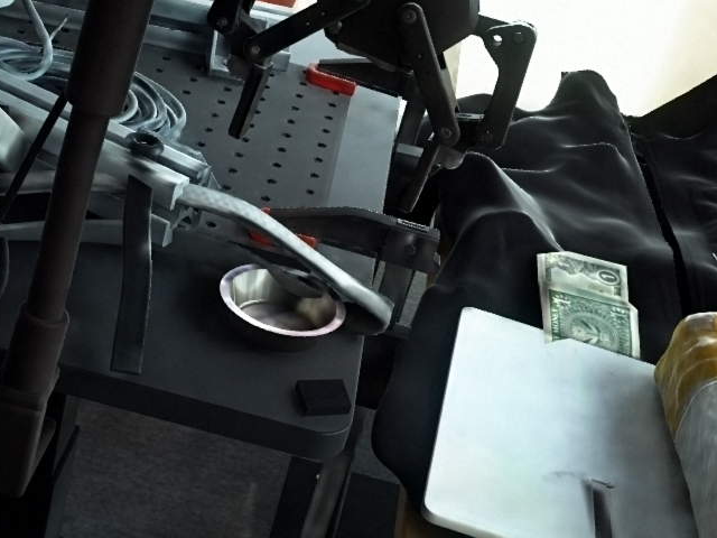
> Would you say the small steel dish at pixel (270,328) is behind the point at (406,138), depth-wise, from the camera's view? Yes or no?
No
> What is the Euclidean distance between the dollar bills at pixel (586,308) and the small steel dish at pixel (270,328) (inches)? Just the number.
10.1
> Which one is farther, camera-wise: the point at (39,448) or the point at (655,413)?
point at (655,413)
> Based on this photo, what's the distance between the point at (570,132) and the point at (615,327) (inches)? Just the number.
12.4
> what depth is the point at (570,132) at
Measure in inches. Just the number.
42.0
